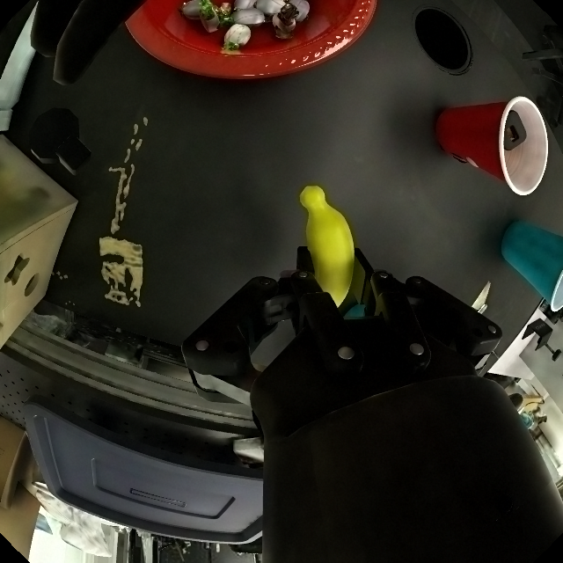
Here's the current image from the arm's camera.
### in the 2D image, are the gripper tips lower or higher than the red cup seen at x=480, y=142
lower

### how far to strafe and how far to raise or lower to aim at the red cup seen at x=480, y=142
right 121 millimeters / up 97 millimeters

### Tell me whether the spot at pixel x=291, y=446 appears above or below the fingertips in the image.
below

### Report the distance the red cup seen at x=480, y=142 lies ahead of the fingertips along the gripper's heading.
12 millimeters

